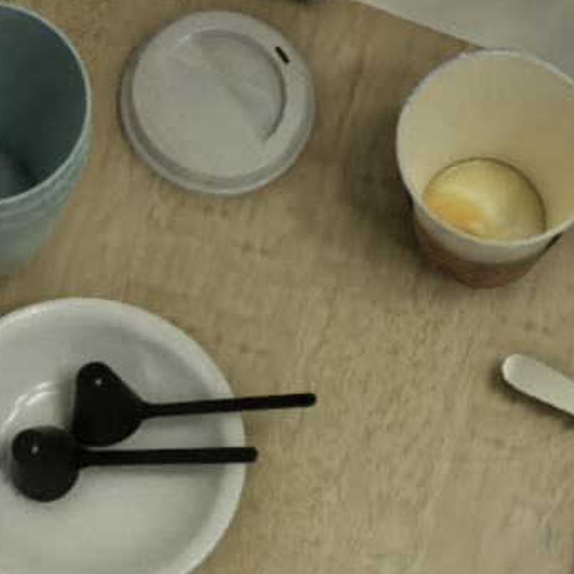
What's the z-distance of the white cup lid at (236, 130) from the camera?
1.4 m
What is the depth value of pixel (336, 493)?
1.3 m
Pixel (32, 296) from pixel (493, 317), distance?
0.2 m
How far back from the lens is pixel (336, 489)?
1.3 m
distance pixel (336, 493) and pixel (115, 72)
0.2 m
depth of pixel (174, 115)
1.4 m
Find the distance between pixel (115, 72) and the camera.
1.4 m
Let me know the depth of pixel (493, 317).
1.4 m
